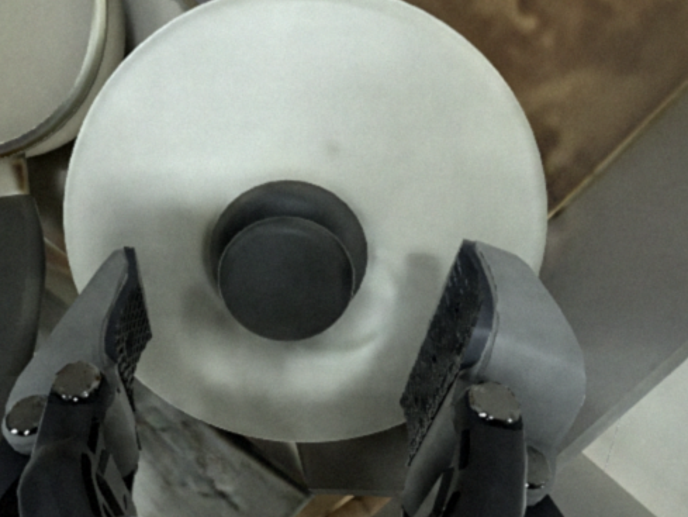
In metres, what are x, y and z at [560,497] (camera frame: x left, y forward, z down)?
(-0.478, 1.149, 0.540)

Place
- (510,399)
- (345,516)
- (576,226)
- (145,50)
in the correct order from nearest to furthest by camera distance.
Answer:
(510,399) < (145,50) < (576,226) < (345,516)

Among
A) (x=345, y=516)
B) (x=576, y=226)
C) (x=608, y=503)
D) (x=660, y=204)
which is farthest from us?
(x=608, y=503)

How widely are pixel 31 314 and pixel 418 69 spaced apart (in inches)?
5.07

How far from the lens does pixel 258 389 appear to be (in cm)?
16.6

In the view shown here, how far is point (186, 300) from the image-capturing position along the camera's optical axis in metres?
0.151

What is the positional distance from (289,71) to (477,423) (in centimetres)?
9.6

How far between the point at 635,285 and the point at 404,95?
9.4 centimetres

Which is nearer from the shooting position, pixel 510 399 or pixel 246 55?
pixel 510 399

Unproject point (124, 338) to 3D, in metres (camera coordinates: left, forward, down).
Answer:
(0.049, 0.102, 0.018)

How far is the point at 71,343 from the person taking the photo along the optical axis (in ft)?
0.302

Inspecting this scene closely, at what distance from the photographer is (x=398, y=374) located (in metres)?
0.167

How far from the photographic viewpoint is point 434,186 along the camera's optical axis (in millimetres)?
143

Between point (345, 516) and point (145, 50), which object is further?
point (345, 516)

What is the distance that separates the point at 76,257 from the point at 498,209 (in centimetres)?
12.7

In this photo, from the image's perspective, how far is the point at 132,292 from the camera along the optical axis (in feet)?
0.343

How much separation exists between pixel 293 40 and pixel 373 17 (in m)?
0.020

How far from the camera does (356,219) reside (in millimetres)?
143

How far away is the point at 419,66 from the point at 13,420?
0.121m

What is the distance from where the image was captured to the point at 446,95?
134mm

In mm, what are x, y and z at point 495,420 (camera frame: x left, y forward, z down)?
(-23, 78, 25)

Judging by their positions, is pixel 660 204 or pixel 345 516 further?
pixel 345 516

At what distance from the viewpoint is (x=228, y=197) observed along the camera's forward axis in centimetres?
13.9
